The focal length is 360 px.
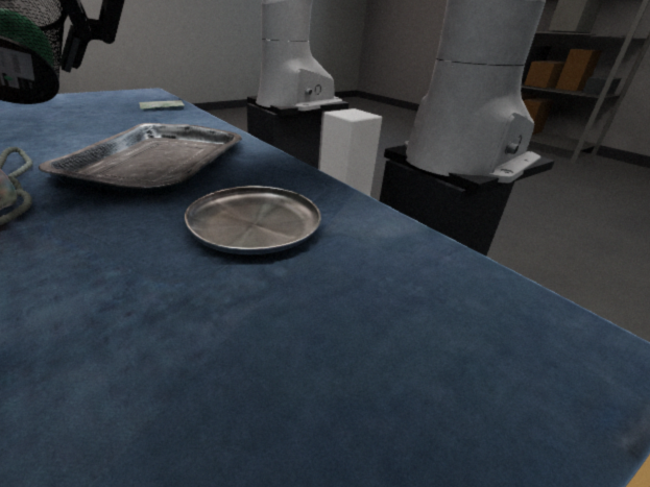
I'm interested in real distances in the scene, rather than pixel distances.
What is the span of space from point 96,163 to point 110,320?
13.50 inches

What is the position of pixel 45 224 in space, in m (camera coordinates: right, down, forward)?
(-0.281, -0.019, 0.337)

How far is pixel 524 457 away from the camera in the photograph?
18.8 centimetres

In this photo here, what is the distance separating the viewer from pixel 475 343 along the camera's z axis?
0.252 m

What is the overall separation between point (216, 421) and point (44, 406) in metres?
0.095

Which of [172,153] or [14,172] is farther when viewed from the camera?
[172,153]

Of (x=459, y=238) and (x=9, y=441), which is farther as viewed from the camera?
(x=459, y=238)

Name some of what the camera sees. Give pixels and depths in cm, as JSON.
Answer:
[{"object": "rectangular metal tray", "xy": [162, 172], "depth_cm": 46.9}, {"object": "round dish", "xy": [242, 221], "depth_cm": 37.1}]

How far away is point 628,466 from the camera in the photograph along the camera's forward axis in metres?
0.191

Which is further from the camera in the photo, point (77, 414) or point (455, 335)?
point (455, 335)

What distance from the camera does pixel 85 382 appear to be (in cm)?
19.6

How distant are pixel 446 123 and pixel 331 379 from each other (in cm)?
40.4

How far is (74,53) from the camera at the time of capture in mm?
317

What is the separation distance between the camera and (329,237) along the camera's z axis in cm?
35.9

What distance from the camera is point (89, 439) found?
17.0 cm

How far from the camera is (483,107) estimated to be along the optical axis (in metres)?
0.474

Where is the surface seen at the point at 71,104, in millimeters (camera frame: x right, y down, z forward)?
(-588, -321, 783)

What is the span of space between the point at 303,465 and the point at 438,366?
10.6cm
